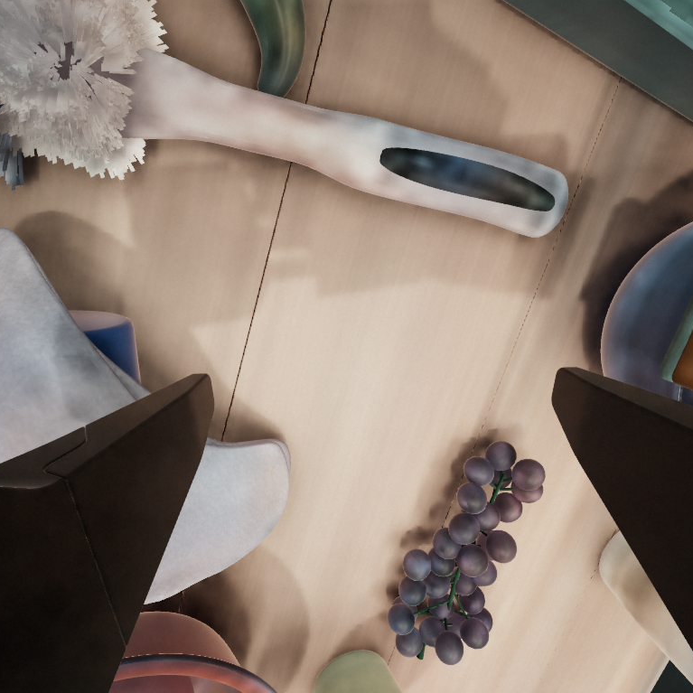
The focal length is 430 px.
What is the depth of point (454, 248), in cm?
21.9
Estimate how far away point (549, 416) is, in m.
0.269
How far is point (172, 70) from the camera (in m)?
0.149
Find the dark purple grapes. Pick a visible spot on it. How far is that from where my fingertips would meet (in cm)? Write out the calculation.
Where the fingertips would meet: pixel (380, 390), depth ≈ 11.0 cm
Dark purple grapes: pixel (435, 582), depth ≈ 26.1 cm
Ahead = object depth − fingertip depth = 26.1 − 11.0 = 15.1 cm
Right of the fingertips ≈ 5.3 cm
Down from the fingertips ≈ 13.1 cm
Straight-line distance = √(ahead² + right² + down²) = √(15.1² + 5.3² + 13.1²) = 20.7 cm
